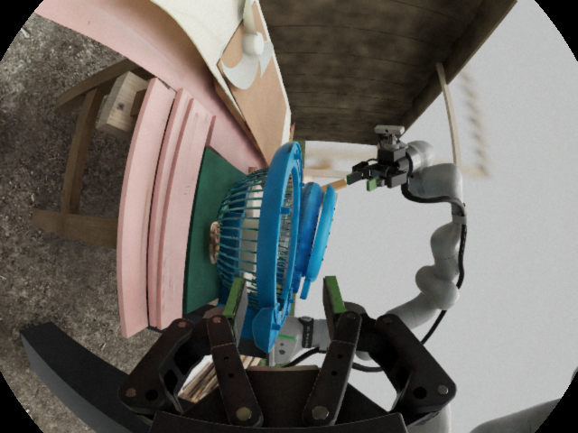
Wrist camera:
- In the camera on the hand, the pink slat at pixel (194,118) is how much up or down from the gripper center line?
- A correction of 134 mm up.
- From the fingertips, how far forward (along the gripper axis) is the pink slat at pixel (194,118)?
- 138 mm more.
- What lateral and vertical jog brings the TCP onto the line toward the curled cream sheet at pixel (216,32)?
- 84 mm left and 247 mm up should do it.
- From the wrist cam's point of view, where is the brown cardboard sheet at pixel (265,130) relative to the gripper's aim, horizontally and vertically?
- 44 mm left and 127 mm up.
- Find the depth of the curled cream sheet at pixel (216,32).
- Depth: 201 mm.
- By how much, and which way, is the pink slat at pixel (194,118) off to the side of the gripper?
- Maybe 111 mm left.
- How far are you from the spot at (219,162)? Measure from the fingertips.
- About 227 mm straight-line.
